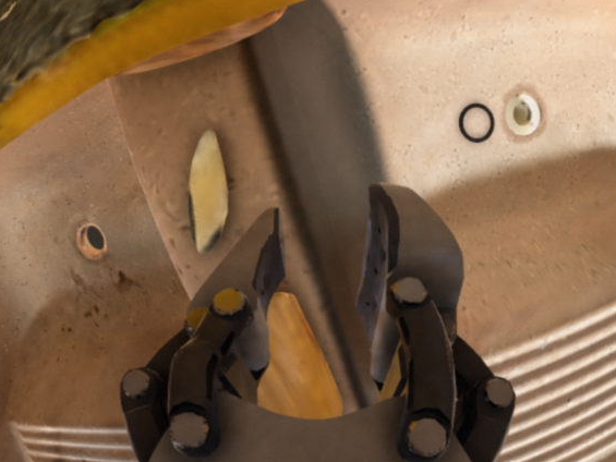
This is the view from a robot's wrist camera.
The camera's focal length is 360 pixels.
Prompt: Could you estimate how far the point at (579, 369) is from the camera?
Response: 290 millimetres

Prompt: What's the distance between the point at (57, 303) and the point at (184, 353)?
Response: 603 millimetres

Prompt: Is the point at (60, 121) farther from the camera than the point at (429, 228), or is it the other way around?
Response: The point at (60, 121)

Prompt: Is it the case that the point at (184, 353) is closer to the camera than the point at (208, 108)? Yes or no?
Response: Yes

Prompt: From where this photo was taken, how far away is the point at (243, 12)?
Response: 67 millimetres

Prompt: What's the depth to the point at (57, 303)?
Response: 504 millimetres

